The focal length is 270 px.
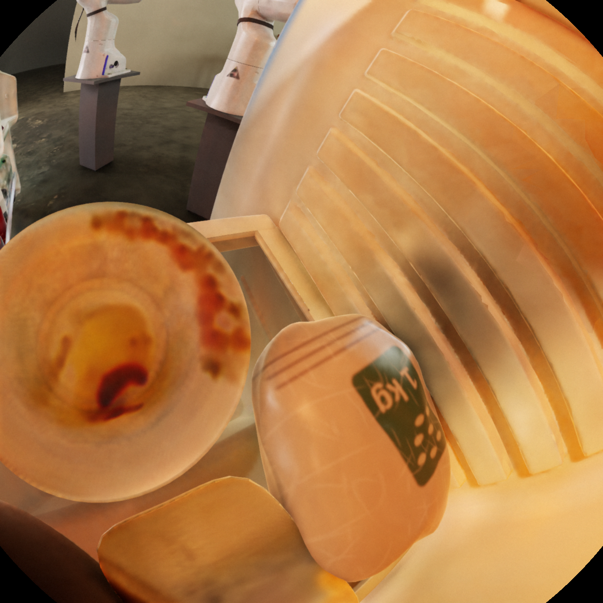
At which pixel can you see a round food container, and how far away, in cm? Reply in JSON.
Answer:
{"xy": [87, 301], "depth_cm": 15.0}

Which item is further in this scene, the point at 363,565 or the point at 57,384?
the point at 57,384

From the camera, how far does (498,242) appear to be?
119 mm

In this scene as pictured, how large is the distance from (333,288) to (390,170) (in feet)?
0.36

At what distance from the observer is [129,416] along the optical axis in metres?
0.12

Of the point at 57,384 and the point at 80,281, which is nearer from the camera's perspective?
the point at 57,384

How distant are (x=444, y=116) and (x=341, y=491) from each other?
0.712 ft

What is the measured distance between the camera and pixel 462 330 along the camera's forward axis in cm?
14.8

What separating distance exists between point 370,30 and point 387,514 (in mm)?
344

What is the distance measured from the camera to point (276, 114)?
0.26m

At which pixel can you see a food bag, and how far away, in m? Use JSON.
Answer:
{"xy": [340, 453], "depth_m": 0.114}

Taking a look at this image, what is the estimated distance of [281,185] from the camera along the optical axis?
282 millimetres

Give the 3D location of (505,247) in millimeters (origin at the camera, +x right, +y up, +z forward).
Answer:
(113, 30, 116)

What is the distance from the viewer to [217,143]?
2.175 ft

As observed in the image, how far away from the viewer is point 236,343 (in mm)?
154

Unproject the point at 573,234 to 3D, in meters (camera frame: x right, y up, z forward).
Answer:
(0.138, 0.034, 0.082)

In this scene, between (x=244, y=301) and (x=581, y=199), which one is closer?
(x=581, y=199)

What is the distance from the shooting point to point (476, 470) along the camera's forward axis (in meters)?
0.14

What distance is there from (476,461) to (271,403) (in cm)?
16.1
